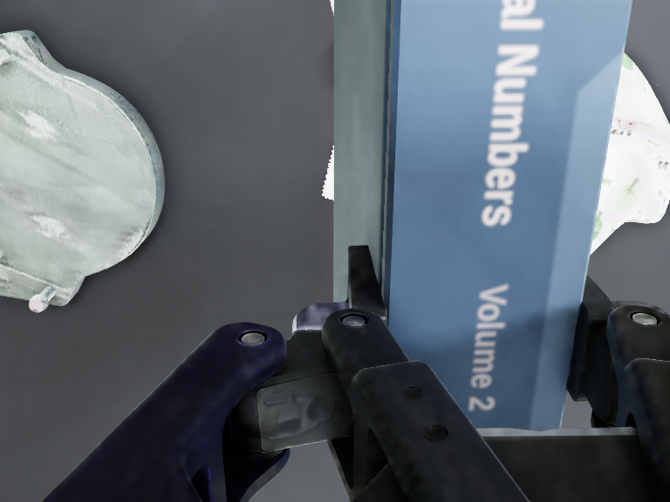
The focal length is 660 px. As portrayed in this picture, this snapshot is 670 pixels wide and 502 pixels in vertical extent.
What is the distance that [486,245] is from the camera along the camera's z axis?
5.01 inches

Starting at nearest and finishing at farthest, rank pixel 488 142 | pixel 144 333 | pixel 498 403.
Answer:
pixel 488 142 < pixel 498 403 < pixel 144 333

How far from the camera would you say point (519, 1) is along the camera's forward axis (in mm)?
110

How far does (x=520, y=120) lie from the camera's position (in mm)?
118

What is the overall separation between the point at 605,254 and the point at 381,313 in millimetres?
390

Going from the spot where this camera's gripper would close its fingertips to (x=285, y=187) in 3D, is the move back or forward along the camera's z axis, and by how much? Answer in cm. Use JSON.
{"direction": "forward", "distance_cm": 28.9}

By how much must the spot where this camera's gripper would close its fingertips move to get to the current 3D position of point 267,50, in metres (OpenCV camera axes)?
(-0.074, -0.137, 0.254)

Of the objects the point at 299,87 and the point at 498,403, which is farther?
the point at 299,87

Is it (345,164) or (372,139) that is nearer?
(372,139)

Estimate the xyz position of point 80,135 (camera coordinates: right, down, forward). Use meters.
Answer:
(-0.165, -0.075, 0.426)

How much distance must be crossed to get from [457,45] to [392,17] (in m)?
0.012

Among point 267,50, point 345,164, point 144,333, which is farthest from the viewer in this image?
point 144,333

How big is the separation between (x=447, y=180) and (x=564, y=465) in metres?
0.054

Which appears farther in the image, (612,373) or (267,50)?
(267,50)

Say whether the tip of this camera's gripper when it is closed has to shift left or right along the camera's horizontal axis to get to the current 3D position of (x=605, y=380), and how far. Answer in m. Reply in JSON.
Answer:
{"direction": "right", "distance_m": 0.022}

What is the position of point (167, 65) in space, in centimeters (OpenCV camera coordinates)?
(-10.9, -12.1, 42.9)

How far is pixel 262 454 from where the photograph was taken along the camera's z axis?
12.0cm

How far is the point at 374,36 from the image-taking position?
0.460 ft

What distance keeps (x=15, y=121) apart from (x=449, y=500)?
0.427 metres

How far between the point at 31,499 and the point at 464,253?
57.1 centimetres

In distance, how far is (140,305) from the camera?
1.628 ft

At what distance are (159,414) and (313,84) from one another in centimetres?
36.2

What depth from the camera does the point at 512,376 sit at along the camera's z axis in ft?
0.457

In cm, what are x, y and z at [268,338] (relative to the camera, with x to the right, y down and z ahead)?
(-1.2, 1.5, 11.6)

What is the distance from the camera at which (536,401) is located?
0.468ft

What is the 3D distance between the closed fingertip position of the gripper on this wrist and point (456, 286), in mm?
40

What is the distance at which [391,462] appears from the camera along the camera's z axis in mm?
87
